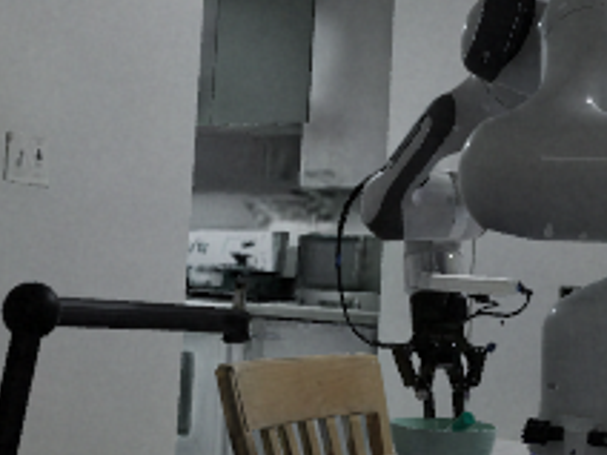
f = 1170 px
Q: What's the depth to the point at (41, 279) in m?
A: 2.34 m.
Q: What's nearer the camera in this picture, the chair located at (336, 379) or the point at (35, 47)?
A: The chair located at (336, 379).
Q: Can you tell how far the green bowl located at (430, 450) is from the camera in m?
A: 1.57 m.
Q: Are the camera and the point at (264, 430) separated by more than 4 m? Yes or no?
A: No.
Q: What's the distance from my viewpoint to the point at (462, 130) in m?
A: 1.43 m.
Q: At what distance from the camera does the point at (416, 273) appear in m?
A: 1.65 m.
